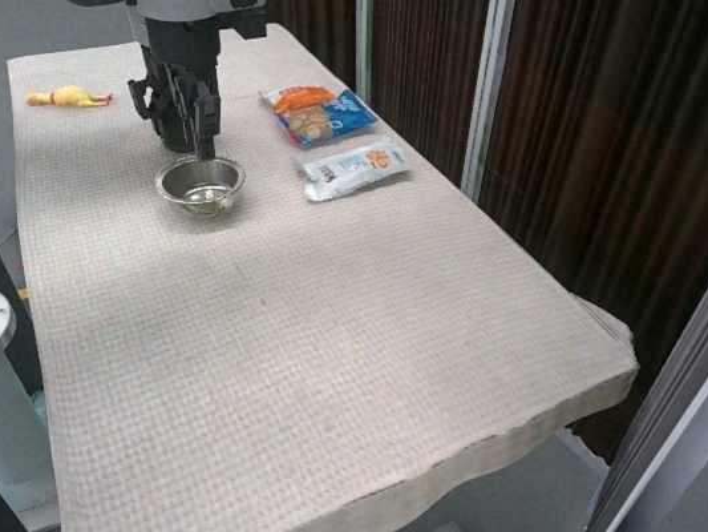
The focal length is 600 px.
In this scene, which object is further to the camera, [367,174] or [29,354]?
[29,354]

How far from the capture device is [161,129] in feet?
3.271

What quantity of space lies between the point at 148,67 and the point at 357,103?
371mm

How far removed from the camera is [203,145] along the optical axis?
0.716 m

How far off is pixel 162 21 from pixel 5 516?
2.799 feet

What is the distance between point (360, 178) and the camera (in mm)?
948

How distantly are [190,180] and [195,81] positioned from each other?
1.000 ft

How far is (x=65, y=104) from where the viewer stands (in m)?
1.130

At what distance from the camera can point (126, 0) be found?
60.9 cm

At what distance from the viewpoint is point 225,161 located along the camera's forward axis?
931 mm

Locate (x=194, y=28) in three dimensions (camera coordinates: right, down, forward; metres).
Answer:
(-0.165, -0.245, 0.627)

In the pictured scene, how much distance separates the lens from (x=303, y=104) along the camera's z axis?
3.747ft

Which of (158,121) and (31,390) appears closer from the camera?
(158,121)

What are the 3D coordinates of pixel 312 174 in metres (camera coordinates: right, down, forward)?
(-0.067, -0.147, 0.974)

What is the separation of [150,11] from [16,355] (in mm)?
959

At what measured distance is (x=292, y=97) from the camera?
1.158 metres

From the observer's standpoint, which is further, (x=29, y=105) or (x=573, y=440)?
(x=573, y=440)
